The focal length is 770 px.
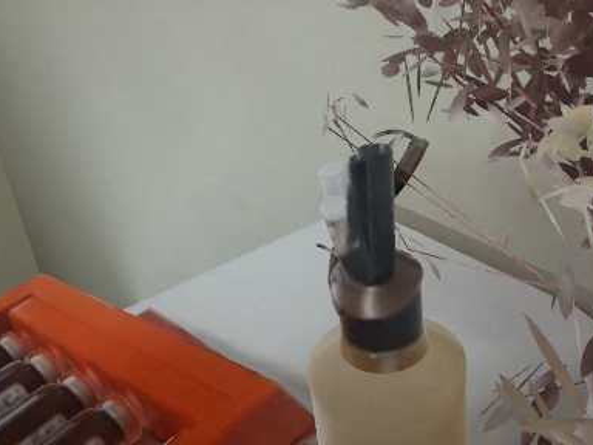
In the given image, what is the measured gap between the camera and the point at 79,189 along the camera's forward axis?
4.614 feet

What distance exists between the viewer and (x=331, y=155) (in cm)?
61.8

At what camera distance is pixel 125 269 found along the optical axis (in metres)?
1.334

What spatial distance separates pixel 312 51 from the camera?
58.6 cm

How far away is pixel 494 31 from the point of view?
17.2cm

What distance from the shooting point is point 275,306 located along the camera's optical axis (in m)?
0.466

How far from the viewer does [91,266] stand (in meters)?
1.566

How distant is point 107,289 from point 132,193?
0.447 meters

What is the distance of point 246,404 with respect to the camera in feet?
0.931

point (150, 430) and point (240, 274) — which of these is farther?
point (240, 274)

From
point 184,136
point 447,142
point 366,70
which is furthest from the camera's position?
point 184,136

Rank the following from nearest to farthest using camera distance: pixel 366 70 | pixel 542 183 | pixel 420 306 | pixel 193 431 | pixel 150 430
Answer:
pixel 420 306
pixel 193 431
pixel 150 430
pixel 542 183
pixel 366 70

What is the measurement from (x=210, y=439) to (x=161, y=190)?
0.766 m

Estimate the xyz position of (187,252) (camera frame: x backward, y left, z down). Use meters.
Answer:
(-1.015, 0.143, 0.039)

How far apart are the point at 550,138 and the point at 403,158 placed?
0.141m

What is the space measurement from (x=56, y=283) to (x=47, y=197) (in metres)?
1.381

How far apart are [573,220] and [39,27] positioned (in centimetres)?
102.4

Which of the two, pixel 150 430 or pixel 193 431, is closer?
pixel 193 431

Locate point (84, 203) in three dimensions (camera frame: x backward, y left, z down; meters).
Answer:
(-1.416, 0.389, -0.035)

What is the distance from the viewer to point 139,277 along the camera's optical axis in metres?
1.273

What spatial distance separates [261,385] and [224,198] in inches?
21.97

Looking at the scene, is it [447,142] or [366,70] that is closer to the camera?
[447,142]

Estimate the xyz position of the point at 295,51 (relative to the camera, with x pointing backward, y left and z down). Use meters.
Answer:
(-0.606, 0.001, -0.133)
